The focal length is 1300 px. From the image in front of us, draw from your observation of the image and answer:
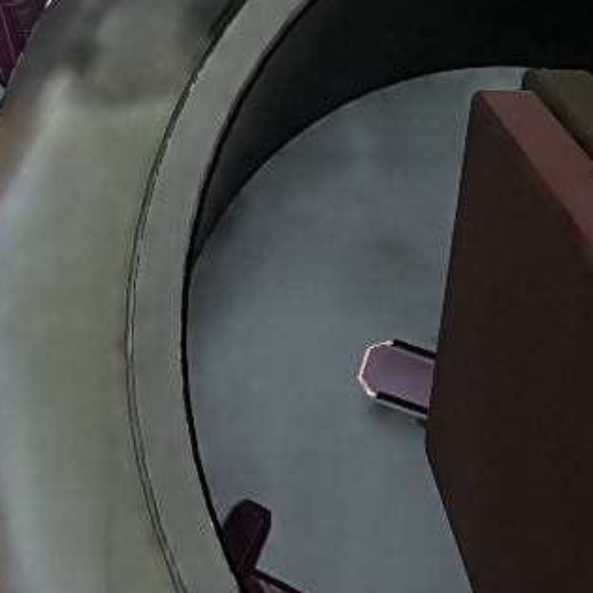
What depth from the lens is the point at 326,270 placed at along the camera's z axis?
139 millimetres

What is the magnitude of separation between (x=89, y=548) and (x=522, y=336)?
0.036 m

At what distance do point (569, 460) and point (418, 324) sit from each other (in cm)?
8.4

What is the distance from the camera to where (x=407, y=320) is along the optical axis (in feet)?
0.456

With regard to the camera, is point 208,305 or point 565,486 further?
point 208,305

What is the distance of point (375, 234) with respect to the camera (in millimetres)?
140

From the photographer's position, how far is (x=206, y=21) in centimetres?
9.3

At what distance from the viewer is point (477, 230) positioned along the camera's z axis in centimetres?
7.0

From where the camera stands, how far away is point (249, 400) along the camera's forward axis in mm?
135

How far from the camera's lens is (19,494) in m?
0.085

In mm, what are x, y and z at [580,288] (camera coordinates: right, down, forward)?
(11, 0, 54)

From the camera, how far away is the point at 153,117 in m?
0.091

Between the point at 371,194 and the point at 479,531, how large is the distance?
0.076m

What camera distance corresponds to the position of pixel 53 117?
0.090 meters

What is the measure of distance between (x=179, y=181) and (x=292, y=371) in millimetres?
50

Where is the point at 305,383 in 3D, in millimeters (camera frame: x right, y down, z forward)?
(1, 9, 136)

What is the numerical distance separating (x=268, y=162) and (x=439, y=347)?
6.6 cm

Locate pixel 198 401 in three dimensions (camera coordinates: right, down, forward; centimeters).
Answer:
(-1.0, 1.1, 13.5)
